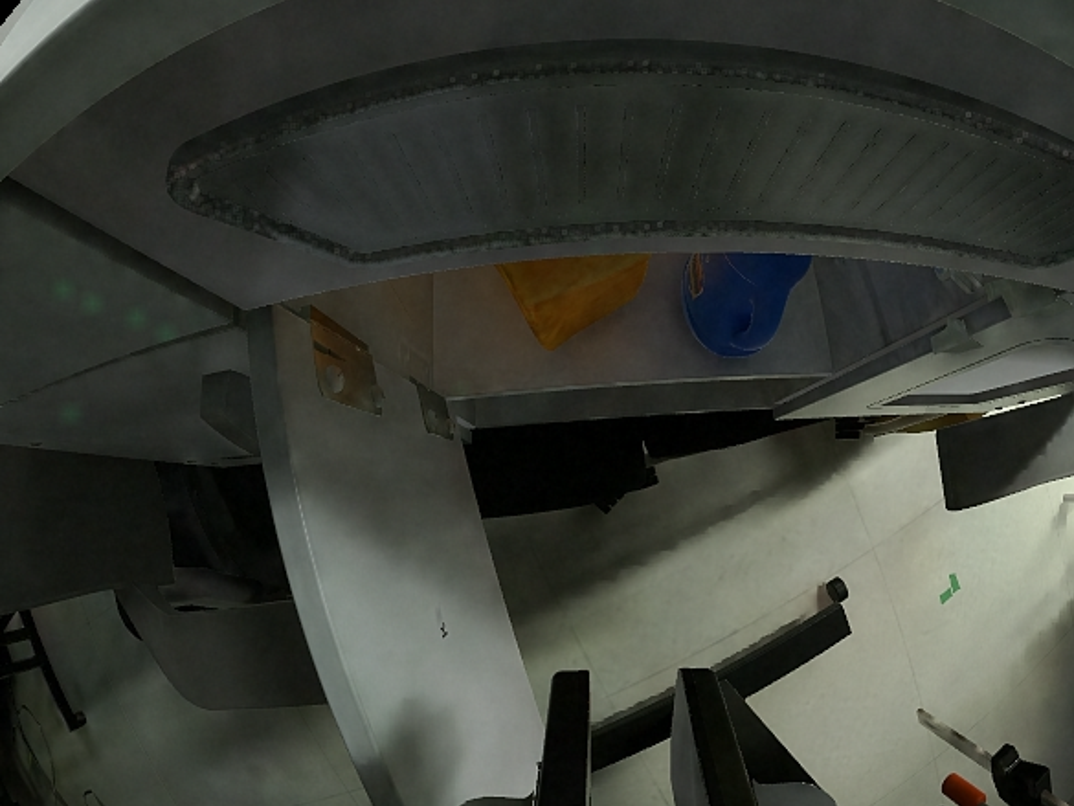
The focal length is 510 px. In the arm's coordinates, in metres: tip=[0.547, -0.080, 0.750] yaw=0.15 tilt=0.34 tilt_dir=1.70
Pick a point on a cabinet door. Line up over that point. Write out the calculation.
Cabinet door: at (404, 645)
Going straight down, the gripper lands at: (590, 519)
Error right in the picture ~ -0.063 m
Error up in the picture ~ -0.004 m
Picture right, in the arm's axes = (cos(yaw), sin(yaw)) = (cos(0.15), sin(0.15)) = (0.989, 0.149)
Picture up, in the arm's axes = (-sin(yaw), cos(yaw)) = (-0.149, 0.989)
Move = error right * picture right + error up * picture up = -0.063 * (0.989, 0.149) + (-0.004) * (-0.149, 0.989) = (-0.062, -0.013) m
New position = tip + move = (0.547, -0.080) + (-0.062, -0.013) = (0.485, -0.093) m
Distance to move = sqrt((-0.062)**2 + (-0.013)**2) = 0.063 m
Already lined up (within 0.02 m)? 0.063 >= 0.02, so no
